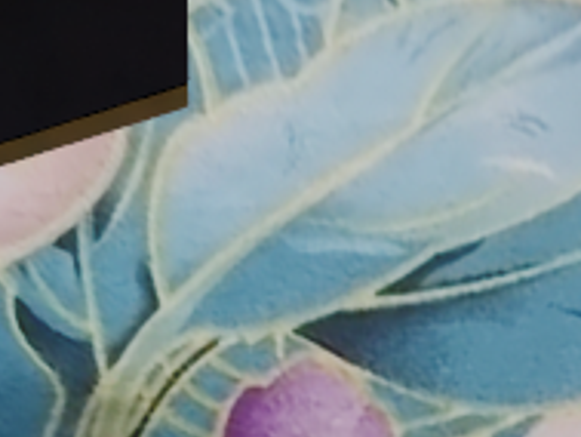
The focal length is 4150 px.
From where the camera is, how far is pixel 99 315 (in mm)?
680

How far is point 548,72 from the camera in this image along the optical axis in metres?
0.709

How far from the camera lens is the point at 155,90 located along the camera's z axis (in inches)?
13.82

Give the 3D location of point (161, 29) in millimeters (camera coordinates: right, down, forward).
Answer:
(-11, -16, 341)

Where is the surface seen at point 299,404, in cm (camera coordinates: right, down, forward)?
(0.1, 3.0, 67.6)

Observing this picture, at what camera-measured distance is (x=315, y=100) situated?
0.702 metres

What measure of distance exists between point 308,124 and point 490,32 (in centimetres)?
3.7

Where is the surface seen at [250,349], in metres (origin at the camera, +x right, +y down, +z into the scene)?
(-0.007, 0.021, 0.679)

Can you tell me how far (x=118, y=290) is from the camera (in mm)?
682

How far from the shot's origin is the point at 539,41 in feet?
2.333

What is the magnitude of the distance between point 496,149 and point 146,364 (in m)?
0.072

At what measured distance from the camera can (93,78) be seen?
34.7cm

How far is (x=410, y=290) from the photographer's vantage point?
687 millimetres

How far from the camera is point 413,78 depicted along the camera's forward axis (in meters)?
0.706
